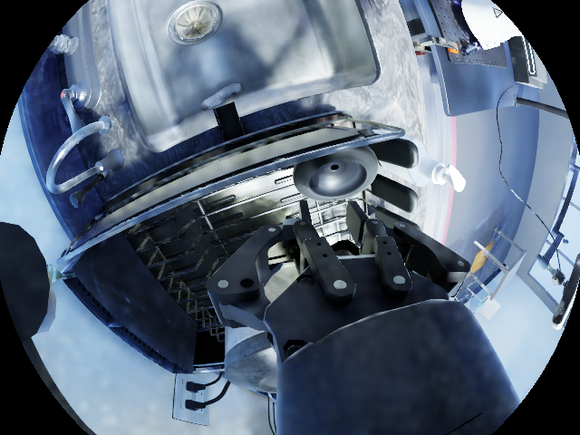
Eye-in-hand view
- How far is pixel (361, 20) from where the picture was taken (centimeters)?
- Depth: 20.7 cm.
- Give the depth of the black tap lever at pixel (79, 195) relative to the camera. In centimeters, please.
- The depth is 15.7 cm.
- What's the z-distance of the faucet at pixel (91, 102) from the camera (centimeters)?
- It's about 16.5 cm away.
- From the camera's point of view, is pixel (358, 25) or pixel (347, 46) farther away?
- I think pixel (347, 46).
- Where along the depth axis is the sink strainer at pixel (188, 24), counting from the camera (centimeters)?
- The depth is 26.4 cm.
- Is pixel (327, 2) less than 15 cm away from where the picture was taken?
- No.
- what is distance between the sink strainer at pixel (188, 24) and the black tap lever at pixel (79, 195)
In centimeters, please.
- My estimate is 41.1 cm.
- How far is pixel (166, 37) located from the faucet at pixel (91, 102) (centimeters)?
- The distance is about 22.4 cm.
